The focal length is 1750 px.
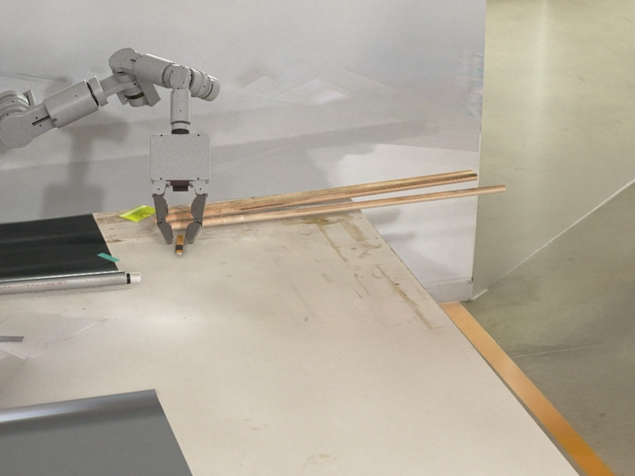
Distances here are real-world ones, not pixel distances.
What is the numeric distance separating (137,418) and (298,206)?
1.212 metres

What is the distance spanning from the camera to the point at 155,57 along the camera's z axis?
4760mm

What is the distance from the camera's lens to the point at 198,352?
3.983 metres

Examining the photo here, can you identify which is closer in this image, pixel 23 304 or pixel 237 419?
pixel 237 419

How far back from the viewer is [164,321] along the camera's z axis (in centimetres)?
412.0

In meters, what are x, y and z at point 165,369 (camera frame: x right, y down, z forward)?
(-0.339, 0.293, 3.908)

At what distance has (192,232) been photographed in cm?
447.5

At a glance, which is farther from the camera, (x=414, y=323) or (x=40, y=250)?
(x=40, y=250)

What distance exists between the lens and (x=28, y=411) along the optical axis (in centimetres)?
372.1

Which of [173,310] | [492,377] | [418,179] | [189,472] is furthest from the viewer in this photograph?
[418,179]

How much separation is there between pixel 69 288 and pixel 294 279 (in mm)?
555

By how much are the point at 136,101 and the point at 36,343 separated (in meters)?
1.109

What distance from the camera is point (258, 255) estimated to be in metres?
4.474

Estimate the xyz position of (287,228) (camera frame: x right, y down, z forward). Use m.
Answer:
(-0.080, -0.025, 4.632)

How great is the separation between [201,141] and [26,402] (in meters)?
1.043

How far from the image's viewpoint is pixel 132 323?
4.108 metres

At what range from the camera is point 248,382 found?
12.662 feet
